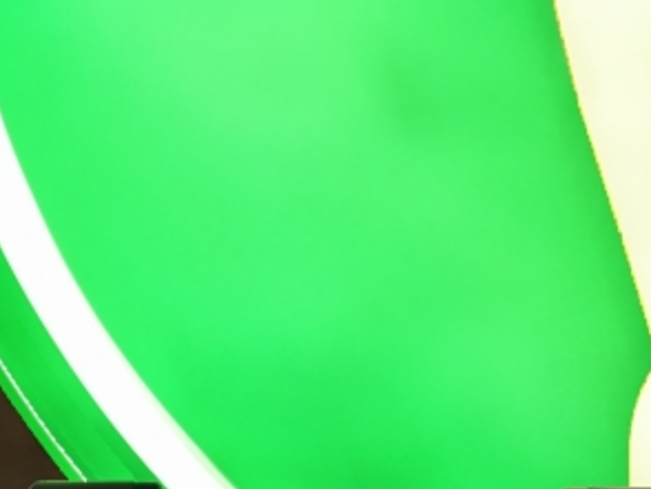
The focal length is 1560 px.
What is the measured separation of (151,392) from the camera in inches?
7.34

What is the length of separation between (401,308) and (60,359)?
51 millimetres

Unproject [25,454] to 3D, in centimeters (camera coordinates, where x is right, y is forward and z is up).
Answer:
(-7.1, 37.5, -5.0)

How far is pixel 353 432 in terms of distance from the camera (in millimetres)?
172

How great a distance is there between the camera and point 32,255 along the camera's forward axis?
0.19 metres

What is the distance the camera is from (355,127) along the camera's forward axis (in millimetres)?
151

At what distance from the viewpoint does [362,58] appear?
5.79 inches

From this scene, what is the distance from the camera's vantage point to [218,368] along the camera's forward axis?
0.589ft

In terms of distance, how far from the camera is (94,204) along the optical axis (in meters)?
0.18

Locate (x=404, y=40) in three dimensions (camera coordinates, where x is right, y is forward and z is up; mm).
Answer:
(7, 143, 19)

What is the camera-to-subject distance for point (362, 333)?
0.16 m

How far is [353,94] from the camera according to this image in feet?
0.49

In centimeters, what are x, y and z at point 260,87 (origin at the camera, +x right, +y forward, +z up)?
(-0.7, 15.6, 1.6)

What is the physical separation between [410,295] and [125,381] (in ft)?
0.15
